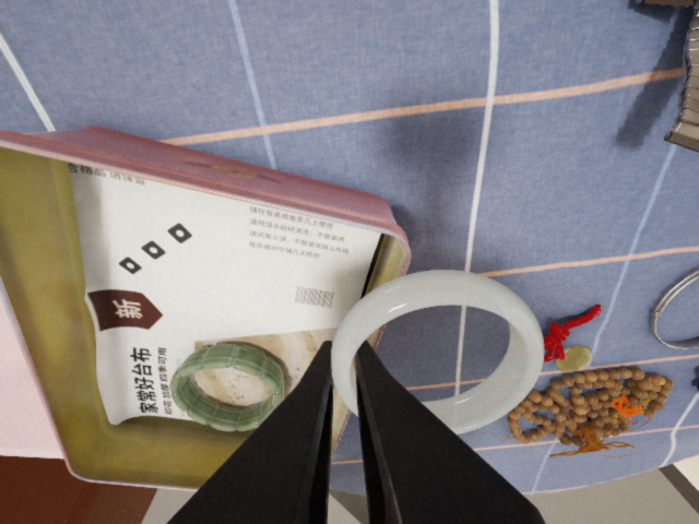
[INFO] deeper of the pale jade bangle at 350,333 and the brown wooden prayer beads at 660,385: The brown wooden prayer beads
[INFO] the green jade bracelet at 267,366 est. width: 7.0 cm
